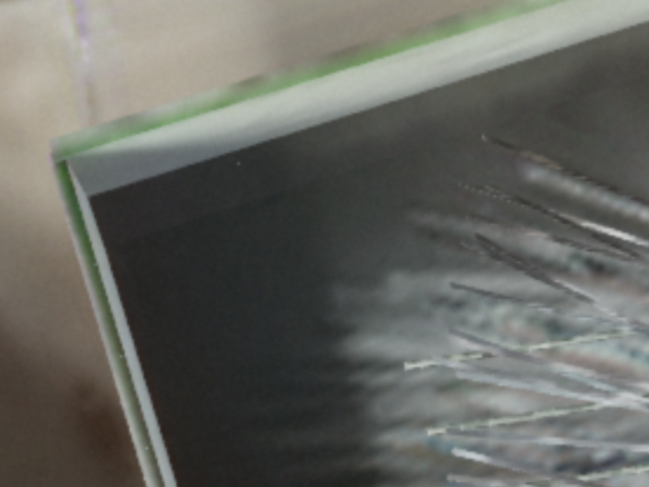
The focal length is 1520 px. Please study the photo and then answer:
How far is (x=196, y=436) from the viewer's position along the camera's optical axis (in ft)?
0.998

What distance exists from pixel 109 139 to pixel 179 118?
0.042ft

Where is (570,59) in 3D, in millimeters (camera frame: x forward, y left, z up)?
(319, -52, 39)

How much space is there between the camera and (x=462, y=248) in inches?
12.42

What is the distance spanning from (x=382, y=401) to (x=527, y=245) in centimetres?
4.5

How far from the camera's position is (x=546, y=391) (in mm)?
303

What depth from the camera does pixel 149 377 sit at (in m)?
0.307

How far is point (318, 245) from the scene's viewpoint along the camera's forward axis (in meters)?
0.315

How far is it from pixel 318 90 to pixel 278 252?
0.046 metres

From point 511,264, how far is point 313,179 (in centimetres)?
4.5

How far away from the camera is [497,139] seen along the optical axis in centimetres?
31.2

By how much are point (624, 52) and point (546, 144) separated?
25mm

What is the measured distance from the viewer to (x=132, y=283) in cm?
31.1

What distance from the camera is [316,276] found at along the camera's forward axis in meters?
0.313

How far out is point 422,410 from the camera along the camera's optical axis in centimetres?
30.7

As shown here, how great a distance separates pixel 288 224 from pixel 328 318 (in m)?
0.022

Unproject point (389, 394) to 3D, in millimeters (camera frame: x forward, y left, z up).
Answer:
(308, -13, -31)

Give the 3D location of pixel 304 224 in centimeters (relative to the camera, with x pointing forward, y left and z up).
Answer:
(31.6, 0.4, 0.4)
